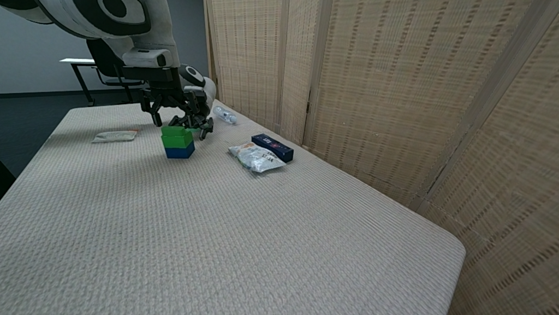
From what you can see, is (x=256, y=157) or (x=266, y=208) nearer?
(x=266, y=208)

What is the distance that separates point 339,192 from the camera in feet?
1.477

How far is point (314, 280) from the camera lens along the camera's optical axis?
0.873 ft

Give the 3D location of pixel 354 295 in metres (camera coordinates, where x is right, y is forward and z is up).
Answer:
(0.110, 0.253, -0.202)

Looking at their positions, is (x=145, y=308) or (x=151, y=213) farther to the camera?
(x=151, y=213)

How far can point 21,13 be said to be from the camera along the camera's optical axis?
0.429m

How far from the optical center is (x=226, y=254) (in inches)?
11.53

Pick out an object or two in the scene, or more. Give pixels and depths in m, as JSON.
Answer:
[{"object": "clear plastic bottle", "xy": [227, 115], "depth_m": 0.806}, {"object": "white snack bag", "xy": [264, 158], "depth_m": 0.518}, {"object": "green block", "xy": [181, 139], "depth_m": 0.508}]

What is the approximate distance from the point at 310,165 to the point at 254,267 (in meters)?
0.342

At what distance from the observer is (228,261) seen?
283mm

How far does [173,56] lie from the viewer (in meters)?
0.423

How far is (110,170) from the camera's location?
0.468 meters

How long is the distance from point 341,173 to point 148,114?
0.962 metres

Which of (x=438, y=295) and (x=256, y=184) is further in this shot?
(x=256, y=184)

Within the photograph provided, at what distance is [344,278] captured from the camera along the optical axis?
27.2cm

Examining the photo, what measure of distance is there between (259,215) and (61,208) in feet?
1.321

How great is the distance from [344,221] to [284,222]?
0.429 feet

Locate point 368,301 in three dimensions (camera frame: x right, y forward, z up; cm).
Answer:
(12.7, 24.7, -20.6)
